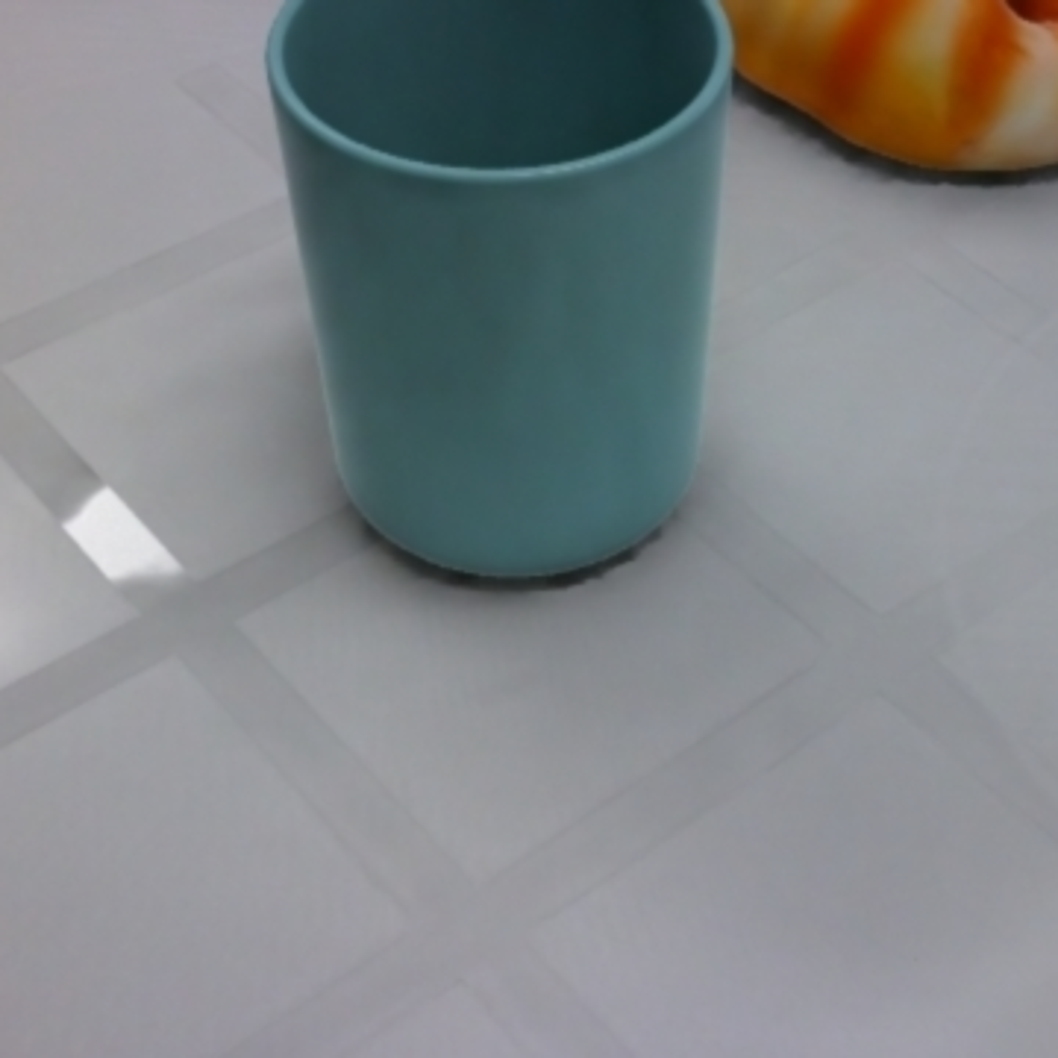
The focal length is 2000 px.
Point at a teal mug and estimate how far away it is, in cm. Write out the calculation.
Location: (533, 236)
Opposite edges: (305, 288), (714, 288)
Size in the image = 714 - 305 = 409 px
Physical size ~ 7.0 cm
Distance = focal length * physical size / size in the image = 2000 * 7.0 / 409 = 34.2 cm
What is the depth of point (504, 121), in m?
0.382
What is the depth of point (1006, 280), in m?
0.441
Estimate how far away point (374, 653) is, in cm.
36.5
